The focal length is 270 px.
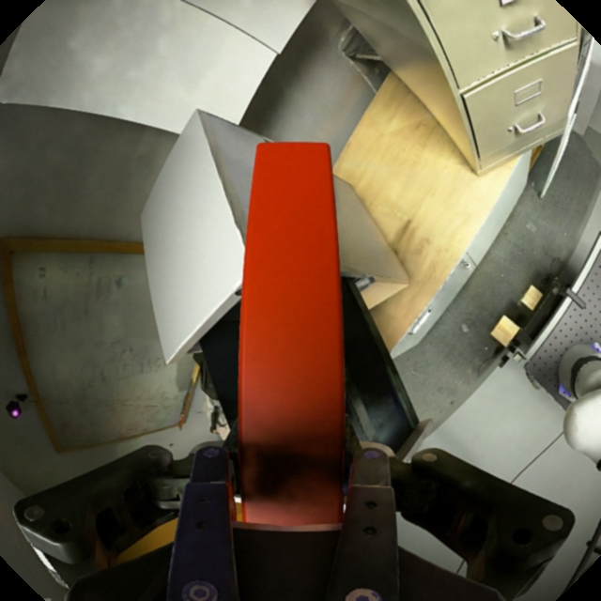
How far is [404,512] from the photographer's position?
67 mm

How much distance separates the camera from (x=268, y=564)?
36mm

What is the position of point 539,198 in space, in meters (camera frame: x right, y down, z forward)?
(1.437, -0.613, 1.101)

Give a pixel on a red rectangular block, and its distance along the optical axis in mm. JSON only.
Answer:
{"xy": [283, 213], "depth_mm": 114}

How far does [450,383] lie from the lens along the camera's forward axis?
153.3 cm

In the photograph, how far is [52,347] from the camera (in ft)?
3.12

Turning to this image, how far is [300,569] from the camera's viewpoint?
35 millimetres

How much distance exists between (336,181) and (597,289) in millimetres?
918

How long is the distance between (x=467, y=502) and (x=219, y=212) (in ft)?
1.43

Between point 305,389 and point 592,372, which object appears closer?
point 305,389

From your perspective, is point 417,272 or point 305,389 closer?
point 305,389

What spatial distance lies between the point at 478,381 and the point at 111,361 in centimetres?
222.6

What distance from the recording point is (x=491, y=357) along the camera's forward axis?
135.9 cm

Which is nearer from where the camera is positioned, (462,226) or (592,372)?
(592,372)

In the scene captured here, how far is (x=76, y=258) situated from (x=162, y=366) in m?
0.97

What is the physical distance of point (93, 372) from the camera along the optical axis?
122.1cm

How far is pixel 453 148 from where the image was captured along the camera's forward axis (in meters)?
0.72

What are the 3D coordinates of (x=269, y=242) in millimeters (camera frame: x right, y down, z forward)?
(-13, -24, 110)
